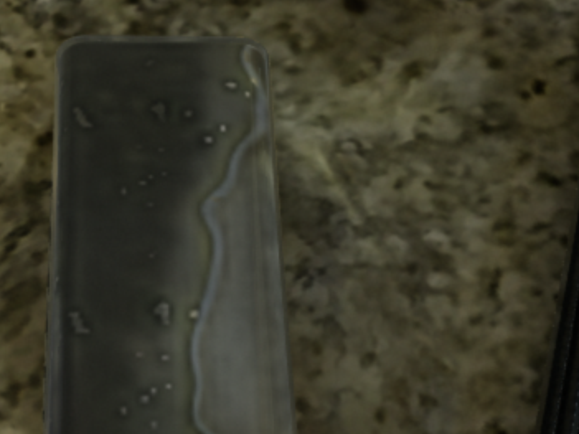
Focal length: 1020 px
Input: Please determine whether point (528, 10) is closer to the camera than the grey spice grinder at (195, 386).
Output: no
Input: Using depth, how far is point (528, 10) from point (538, 91)?
Output: 1.2 in
Input: What distance separates point (505, 75) from the camera?
Output: 12.8 in
Input: Guess how far point (28, 141) is from the lens.
Output: 11.7 in
Input: Length of the straight line joining point (418, 352) and the grey spice grinder at (195, 386)?
Output: 3.4 in
Input: what depth is point (538, 91) at
Output: 12.7 in
Input: Depth to point (292, 68), please.
Output: 12.5 in
Input: Estimate the distance from the camera to point (414, 225).
Output: 11.7 in
